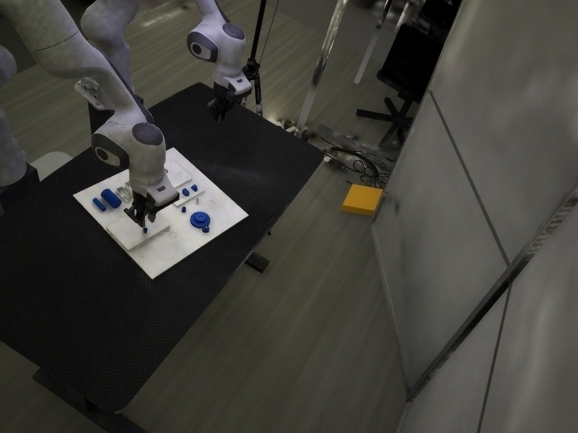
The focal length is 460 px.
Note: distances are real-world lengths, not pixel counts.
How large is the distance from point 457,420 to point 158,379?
116.6 centimetres

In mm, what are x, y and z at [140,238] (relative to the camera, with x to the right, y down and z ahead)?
(-435, 64, 1354)

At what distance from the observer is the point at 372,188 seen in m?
2.804

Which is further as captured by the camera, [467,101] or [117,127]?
[467,101]

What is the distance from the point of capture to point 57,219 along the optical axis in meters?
1.350

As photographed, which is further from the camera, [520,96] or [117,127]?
[520,96]

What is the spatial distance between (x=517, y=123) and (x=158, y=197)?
1.059 metres

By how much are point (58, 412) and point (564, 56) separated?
1.999m

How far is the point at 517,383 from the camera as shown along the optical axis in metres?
0.942

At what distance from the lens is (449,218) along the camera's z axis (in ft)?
5.821

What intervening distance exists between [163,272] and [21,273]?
364 millimetres

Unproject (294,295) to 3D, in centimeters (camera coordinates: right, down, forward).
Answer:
(2.6, 38.6, 226.0)

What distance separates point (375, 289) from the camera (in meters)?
2.397

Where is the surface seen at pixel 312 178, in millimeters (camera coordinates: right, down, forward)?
(146, -232, 2809)

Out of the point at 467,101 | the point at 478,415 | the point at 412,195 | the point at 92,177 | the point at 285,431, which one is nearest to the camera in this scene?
the point at 478,415

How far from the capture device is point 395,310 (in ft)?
7.440

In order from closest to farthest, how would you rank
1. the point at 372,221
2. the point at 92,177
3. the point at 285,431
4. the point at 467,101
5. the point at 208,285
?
1. the point at 208,285
2. the point at 92,177
3. the point at 467,101
4. the point at 285,431
5. the point at 372,221

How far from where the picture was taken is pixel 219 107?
5.163 ft

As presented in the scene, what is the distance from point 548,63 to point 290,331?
4.820 ft

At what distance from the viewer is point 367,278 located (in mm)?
2431

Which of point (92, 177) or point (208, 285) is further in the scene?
point (92, 177)

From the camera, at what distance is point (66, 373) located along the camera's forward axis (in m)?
1.095

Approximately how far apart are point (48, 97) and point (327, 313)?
2.035 meters
